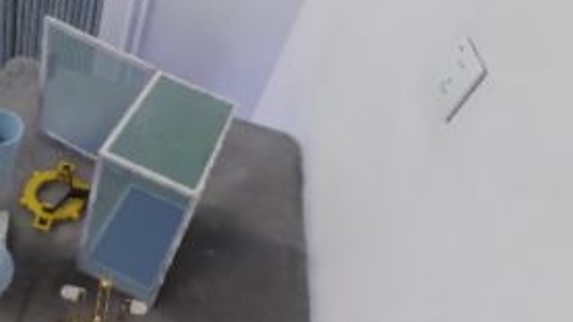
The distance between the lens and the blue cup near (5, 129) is 0.708 metres.
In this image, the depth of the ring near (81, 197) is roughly 0.933 metres.
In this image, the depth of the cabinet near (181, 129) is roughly 0.768 metres.
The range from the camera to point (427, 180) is 0.768 metres.
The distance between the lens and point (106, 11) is 1.793 metres.
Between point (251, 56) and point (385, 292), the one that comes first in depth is point (385, 292).
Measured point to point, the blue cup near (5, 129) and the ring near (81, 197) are 0.256 metres apart.
